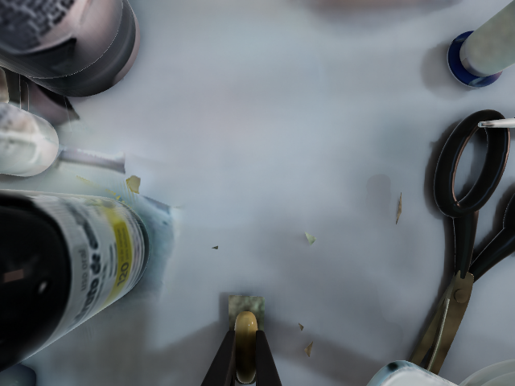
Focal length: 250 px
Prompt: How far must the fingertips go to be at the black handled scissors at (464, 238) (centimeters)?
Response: 11.4 cm

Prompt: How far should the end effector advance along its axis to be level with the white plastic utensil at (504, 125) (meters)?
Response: 0.041 m

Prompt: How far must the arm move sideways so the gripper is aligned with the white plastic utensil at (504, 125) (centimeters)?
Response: 11.8 cm right

